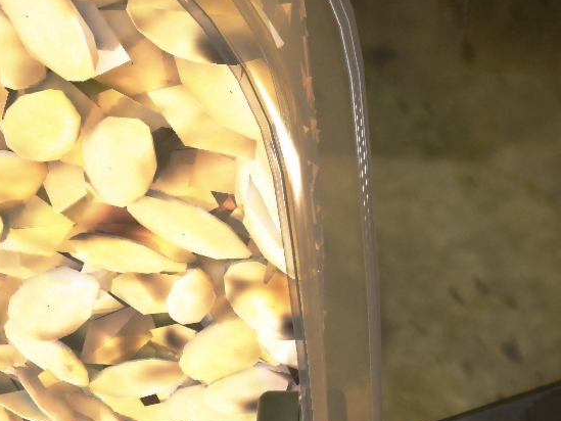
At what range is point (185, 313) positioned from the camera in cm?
12.5

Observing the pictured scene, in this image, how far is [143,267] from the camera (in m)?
0.123

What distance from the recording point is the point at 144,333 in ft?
0.451

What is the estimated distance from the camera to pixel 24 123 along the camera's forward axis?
10.7cm

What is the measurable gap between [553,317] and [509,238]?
0.035 metres

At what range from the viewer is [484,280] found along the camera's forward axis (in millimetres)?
266

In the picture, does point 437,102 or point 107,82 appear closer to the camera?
point 107,82

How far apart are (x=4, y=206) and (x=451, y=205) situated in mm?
167

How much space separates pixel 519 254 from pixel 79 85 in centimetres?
18.3

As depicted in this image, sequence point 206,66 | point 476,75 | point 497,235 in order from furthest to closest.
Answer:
point 497,235
point 476,75
point 206,66

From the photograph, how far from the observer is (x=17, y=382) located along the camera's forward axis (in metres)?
0.155

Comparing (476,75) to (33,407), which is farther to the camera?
(476,75)

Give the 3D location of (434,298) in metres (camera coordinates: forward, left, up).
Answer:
(0.275, -0.055, -0.031)

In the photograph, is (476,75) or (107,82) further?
(476,75)

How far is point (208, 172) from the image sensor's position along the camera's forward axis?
11.1cm

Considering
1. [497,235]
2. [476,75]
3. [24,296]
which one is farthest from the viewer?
[497,235]

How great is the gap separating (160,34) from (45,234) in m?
0.043

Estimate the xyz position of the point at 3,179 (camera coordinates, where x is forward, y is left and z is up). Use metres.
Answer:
(0.116, 0.040, 0.005)

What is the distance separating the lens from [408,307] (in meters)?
0.280

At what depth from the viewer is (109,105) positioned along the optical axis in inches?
4.31

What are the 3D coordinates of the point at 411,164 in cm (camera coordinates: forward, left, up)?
(25.1, -4.2, 1.5)

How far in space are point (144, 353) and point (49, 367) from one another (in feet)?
0.054
